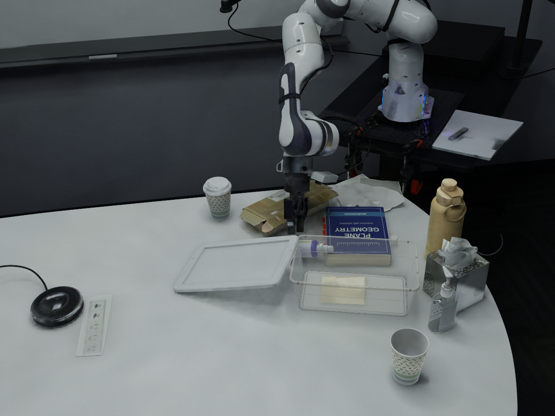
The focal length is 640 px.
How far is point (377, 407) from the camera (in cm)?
143.1
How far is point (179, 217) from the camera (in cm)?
206.4
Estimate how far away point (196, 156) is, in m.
3.18
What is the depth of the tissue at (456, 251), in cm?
161.9
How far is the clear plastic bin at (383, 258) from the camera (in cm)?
165.2
